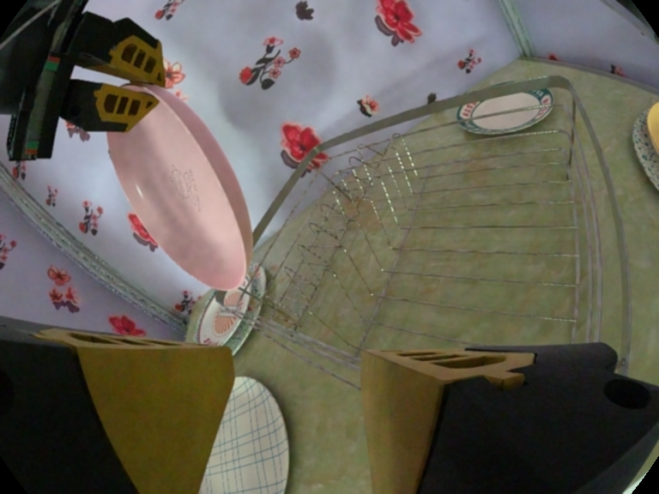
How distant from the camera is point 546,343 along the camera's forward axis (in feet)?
0.53

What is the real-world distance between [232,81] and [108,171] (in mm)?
346

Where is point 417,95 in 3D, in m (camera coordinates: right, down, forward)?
(0.180, -0.310, 0.471)

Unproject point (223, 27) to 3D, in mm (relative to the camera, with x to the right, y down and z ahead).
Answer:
(-190, -395, 342)

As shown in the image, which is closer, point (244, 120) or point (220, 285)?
point (220, 285)

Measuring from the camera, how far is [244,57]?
15.21 inches

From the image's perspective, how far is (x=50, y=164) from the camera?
378mm

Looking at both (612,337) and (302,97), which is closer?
(612,337)

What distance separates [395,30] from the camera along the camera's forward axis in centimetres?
38.7

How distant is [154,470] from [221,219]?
0.19 meters

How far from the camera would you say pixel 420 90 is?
46.5 cm

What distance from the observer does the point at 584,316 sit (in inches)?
5.80

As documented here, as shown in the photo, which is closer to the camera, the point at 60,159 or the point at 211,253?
the point at 211,253

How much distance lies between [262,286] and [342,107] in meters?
0.37

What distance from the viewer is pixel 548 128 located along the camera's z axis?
0.892ft

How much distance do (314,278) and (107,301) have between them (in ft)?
1.94

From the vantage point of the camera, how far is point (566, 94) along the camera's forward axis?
272 mm
